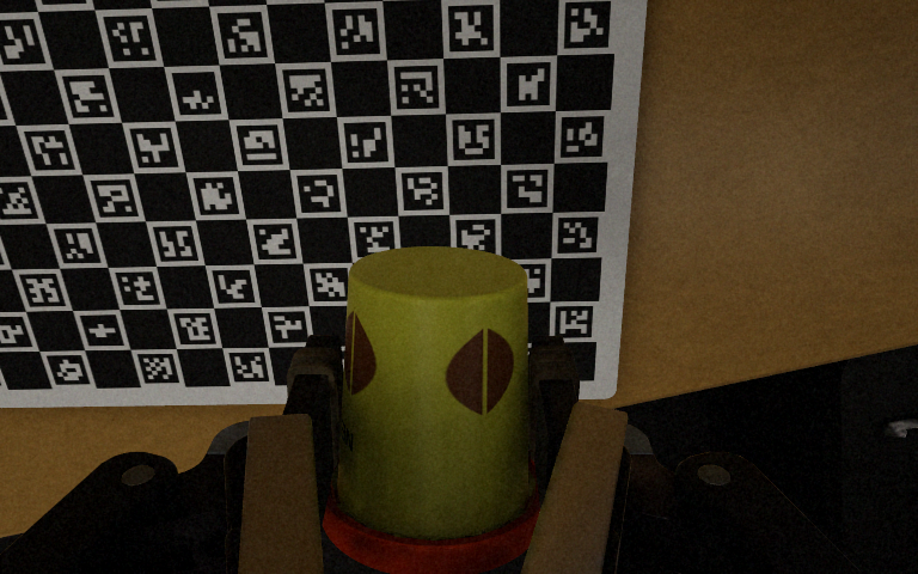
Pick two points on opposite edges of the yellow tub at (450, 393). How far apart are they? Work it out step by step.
Real size ≈ 3.7 cm
Opposite edges: (343, 393), (528, 393)
Size in the image = 528 - 343 = 185 px
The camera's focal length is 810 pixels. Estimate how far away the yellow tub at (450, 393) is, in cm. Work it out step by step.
Depth = focal length * real size / size in the image = 810 * 3.7 / 185 = 16.2 cm
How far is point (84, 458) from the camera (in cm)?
39.1
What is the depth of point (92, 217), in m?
0.32
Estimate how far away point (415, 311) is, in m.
0.15
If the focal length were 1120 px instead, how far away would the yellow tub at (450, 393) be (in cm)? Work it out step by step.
Depth = focal length * real size / size in the image = 1120 * 3.7 / 185 = 22.4 cm
